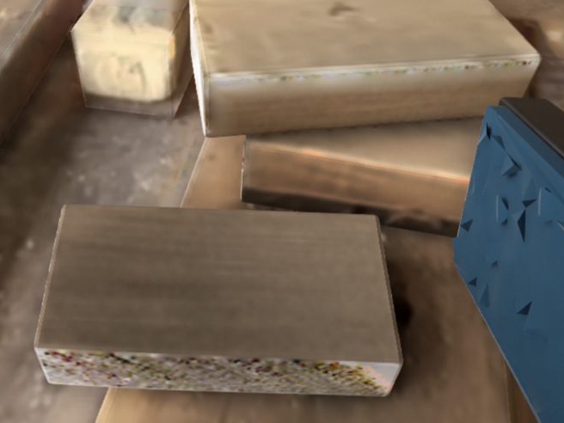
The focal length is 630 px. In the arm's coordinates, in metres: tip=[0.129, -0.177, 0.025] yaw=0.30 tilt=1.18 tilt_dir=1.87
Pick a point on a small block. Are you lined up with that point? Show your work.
Small block: pixel (114, 36)
Spot straight below the gripper: (214, 249)
Offset right in the picture ~ -0.023 m
Offset up in the picture ~ 0.056 m
Picture right, in the arm's axes = (cos(yaw), sin(yaw)) = (cos(0.30), sin(0.30)) = (0.955, 0.296)
Picture up, in the arm's axes = (-sin(yaw), cos(yaw)) = (-0.296, 0.955)
Move = offset right * picture right + offset up * picture up = -0.023 * (0.955, 0.296) + 0.056 * (-0.296, 0.955) = (-0.039, 0.047) m
Goal = tip + move = (0.129, -0.177) + (-0.039, 0.047) = (0.090, -0.130) m
Distance to move = sqrt((-0.039)**2 + 0.047**2) = 0.061 m
Lined up (within 0.02 m)? 0.061 >= 0.02, so no
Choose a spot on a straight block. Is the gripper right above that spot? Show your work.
Straight block: pixel (342, 82)
Spot straight below the gripper: (214, 249)
Offset right in the picture ~ 0.018 m
Offset up in the picture ~ 0.021 m
Picture right, in the arm's axes = (cos(yaw), sin(yaw)) = (cos(0.30), sin(0.30)) = (0.955, 0.296)
Picture up, in the arm's axes = (-sin(yaw), cos(yaw)) = (-0.296, 0.955)
Move = offset right * picture right + offset up * picture up = 0.018 * (0.955, 0.296) + 0.021 * (-0.296, 0.955) = (0.011, 0.025) m
Goal = tip + move = (0.129, -0.177) + (0.011, 0.025) = (0.140, -0.152) m
Distance to move = sqrt(0.011**2 + 0.025**2) = 0.027 m
Lined up (within 0.02 m)? 0.027 >= 0.02, so no
